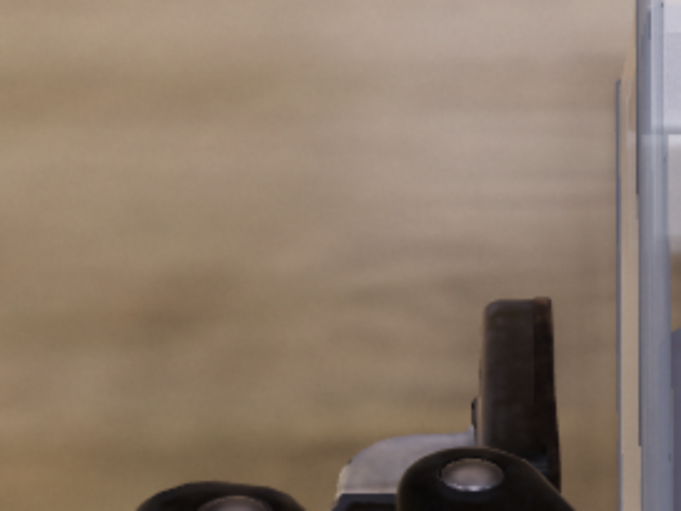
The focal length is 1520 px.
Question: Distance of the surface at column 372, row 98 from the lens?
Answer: 20.4 cm

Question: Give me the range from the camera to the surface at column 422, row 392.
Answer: 19.3 cm

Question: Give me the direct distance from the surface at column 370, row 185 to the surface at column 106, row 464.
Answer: 4.8 cm

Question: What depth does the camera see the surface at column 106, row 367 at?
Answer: 19.8 cm

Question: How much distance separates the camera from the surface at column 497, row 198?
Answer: 19.8 cm

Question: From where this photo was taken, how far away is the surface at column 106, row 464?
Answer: 19.5 cm

